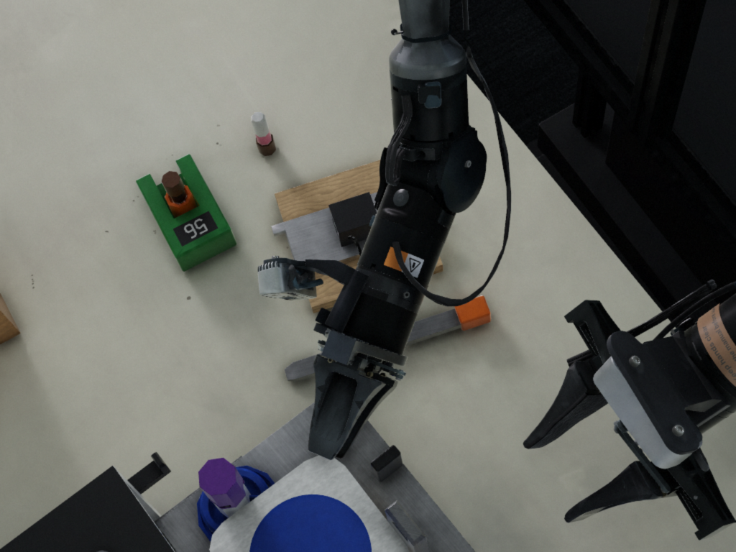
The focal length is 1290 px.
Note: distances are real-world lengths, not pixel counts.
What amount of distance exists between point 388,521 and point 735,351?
12.69 inches

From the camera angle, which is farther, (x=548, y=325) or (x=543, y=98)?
(x=543, y=98)

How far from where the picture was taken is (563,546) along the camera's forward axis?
104.4 cm

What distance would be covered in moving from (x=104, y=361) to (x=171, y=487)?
0.134 m

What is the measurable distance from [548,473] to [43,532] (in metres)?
0.412

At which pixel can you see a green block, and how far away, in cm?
[203, 227], 115.2 cm

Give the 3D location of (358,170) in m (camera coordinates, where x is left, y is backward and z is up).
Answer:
(0.009, -1.183, 0.097)

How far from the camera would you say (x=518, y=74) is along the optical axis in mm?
2102

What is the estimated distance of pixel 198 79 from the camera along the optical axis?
4.116 ft

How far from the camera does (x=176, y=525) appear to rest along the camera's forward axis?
1015 mm

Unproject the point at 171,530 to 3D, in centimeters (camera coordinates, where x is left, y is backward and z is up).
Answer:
(15.5, -101.4, -20.0)

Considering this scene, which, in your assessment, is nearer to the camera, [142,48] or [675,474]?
[675,474]

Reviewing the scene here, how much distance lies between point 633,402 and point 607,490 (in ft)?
0.335

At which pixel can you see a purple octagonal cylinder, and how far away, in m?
(211, 476), 0.934 m

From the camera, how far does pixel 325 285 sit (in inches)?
44.83

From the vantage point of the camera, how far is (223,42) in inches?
49.98

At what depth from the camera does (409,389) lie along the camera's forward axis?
1109 mm

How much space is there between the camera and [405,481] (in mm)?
1015

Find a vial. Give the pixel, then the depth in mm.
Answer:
(172,186), 1124 mm

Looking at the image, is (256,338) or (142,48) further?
(142,48)
